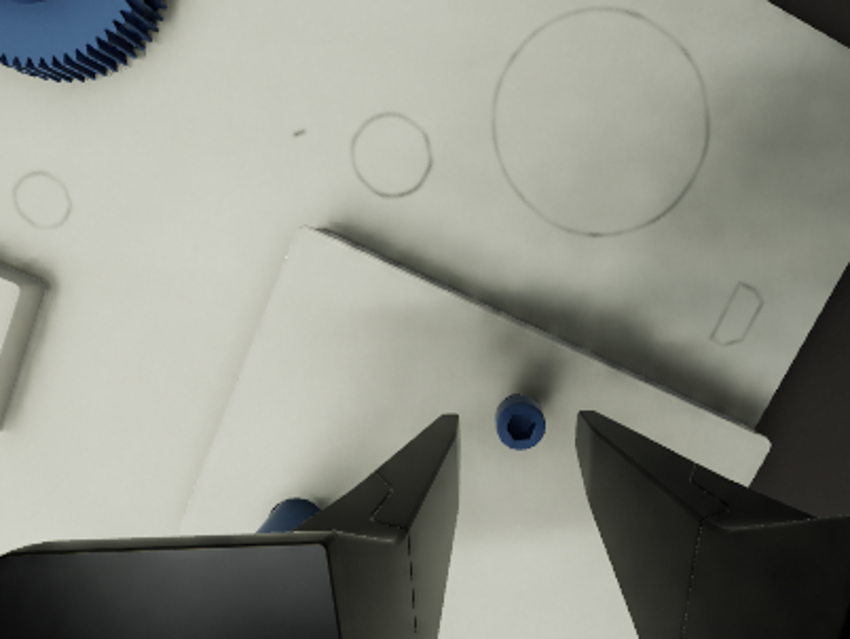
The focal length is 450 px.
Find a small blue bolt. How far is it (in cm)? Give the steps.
Location: (519, 424)
Endpoints: (501, 404), (538, 441)
Apparent size = sqrt((538 - 501)**2 + (441 - 404)**2) = 52 px
Actual size ~ 1.4 cm
Distance from the camera = focal length * actual size / apparent size = 450 * 1.4 / 52 = 12.1 cm
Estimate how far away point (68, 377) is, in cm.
13.8
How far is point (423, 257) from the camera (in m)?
0.136
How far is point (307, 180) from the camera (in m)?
0.131
